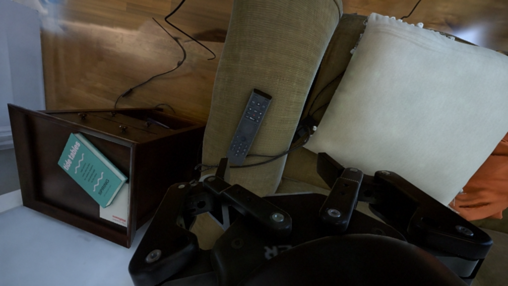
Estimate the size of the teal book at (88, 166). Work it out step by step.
Real size ~ 23.8 cm
Opposite edges: (66, 145), (117, 194)
Size in pixels = sqrt((117 - 66)**2 + (194 - 145)**2) = 71 px
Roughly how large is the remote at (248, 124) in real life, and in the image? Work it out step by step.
Real size ~ 17.8 cm
Opposite edges: (232, 162), (263, 92)
Size in pixels = sqrt((263 - 232)**2 + (162 - 92)**2) = 77 px
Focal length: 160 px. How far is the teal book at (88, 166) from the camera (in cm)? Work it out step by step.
Distance = focal length * real size / size in pixels = 160 * 23.8 / 71 = 53.6 cm
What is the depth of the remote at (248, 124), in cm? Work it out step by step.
Distance = focal length * real size / size in pixels = 160 * 17.8 / 77 = 37.0 cm
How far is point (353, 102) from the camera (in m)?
0.46
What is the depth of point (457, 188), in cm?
47.1
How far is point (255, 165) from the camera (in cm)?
42.7
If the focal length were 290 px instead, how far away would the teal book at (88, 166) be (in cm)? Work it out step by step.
Distance = focal length * real size / size in pixels = 290 * 23.8 / 71 = 97.2 cm
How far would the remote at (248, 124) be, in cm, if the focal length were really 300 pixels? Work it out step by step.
Distance = focal length * real size / size in pixels = 300 * 17.8 / 77 = 69.4 cm
